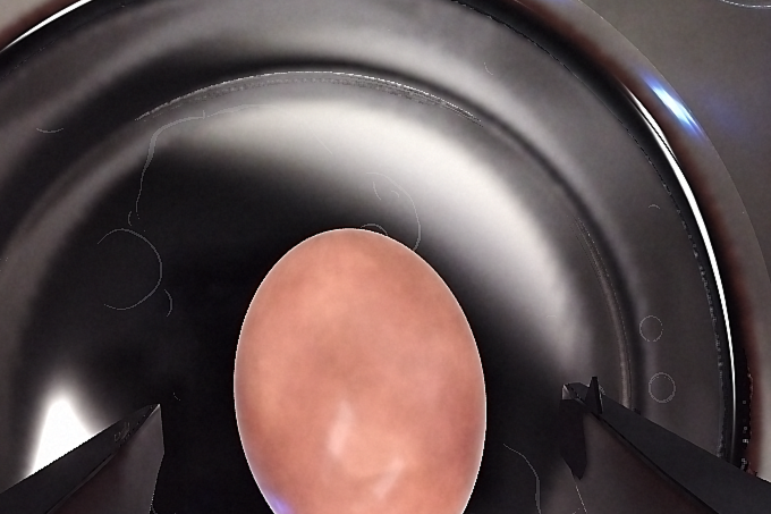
> sideways and vertical correction to aim the gripper at point 294,124, in millimetres?
The offset is 13 millimeters to the left and 47 millimeters up.
> Is point 556,452 on the gripper's right or left side?
The answer is right.
> Question for the scene: gripper goes 9 millimeters ahead in its facing direction — is point 556,452 still beyond it?
Yes
> How far does the hand need to go straight ahead to be even with point 294,124, in millimetres?
36 millimeters forward.
> Give the vertical distance between the gripper's pointing direction and point 556,452 in the hand-mounted camera view. I need it in millimetres.
You need 19 millimeters down.
